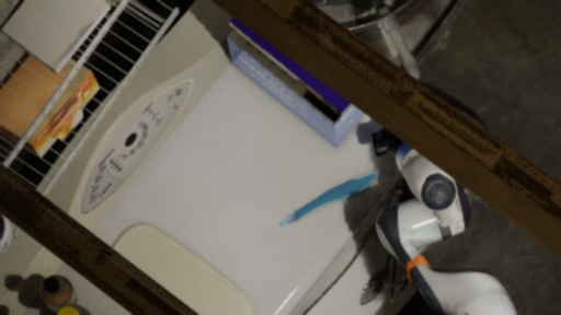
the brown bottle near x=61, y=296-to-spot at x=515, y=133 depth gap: 1.13 metres
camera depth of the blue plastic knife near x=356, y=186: 4.30 metres
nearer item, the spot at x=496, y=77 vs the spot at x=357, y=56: the spot at x=357, y=56
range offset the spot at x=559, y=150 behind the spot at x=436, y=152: 2.51 metres
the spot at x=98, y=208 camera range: 4.27 metres
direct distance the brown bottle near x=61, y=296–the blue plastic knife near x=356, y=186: 0.65 metres
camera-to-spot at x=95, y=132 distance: 4.19 metres
